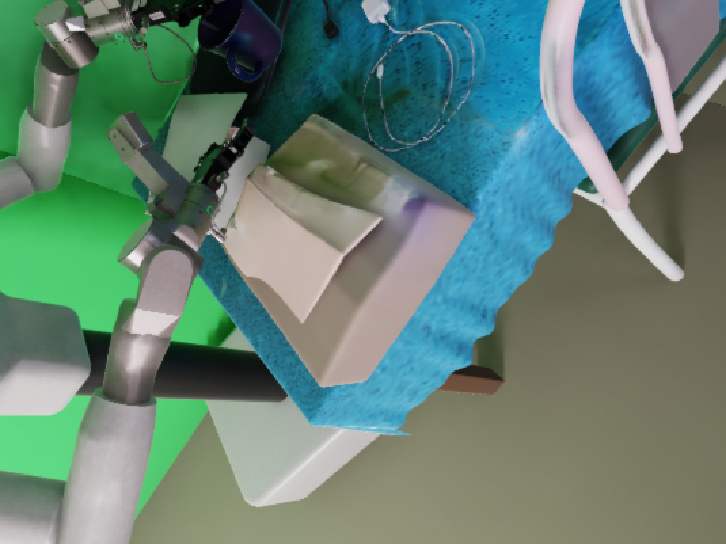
Looking through the camera, the point at (380, 151) is about 77.7cm away.
Looking through the camera, the beige box at (383, 240) is about 62.5cm away.
Looking through the camera, the point at (543, 404) is about 130.3cm away.
Looking through the camera, the point at (694, 265) is about 120.8cm away.
Looking through the camera, the dark mug at (228, 22) is about 76.3cm away.
Looking through the camera, the point at (466, 457) is about 137.1cm away.
